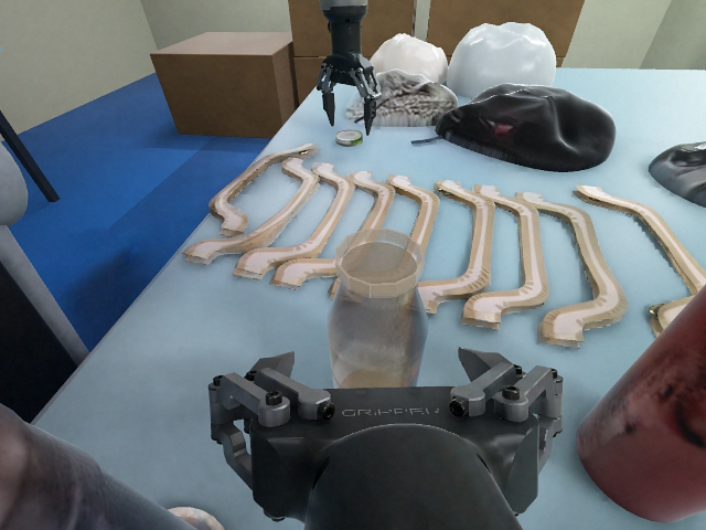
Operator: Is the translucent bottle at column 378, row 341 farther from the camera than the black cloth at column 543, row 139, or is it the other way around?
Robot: The black cloth.
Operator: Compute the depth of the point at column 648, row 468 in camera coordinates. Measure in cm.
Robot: About 20.0 centimeters.
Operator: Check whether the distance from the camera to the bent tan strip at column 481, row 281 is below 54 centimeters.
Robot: Yes.
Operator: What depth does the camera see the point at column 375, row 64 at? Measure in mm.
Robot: About 955 millimeters.
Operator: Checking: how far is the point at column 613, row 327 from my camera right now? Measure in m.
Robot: About 0.338 meters.
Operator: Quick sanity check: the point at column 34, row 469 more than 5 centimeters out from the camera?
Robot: Yes.
